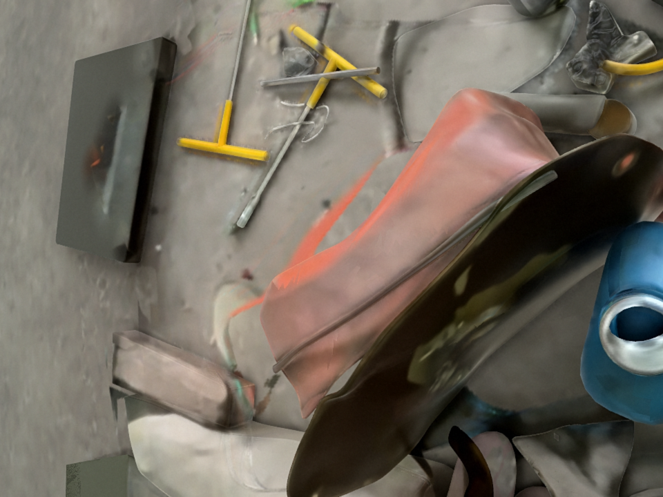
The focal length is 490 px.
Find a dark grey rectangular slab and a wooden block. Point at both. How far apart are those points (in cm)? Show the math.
Dark grey rectangular slab: at (116, 157), depth ≈ 86.5 cm
Wooden block: at (140, 375), depth ≈ 76.6 cm
Gap in the image plane ≈ 37.0 cm
Depth gap = 86.5 - 76.6 = 9.9 cm
Straight-line distance = √(gap in the image plane² + depth gap²) = √(37.0² + 9.9²) = 38.3 cm
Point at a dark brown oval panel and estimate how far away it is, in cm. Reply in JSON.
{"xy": [376, 293], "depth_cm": 32.1}
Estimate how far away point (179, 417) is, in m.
0.675
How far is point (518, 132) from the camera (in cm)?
34.1
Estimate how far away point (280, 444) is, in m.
0.598
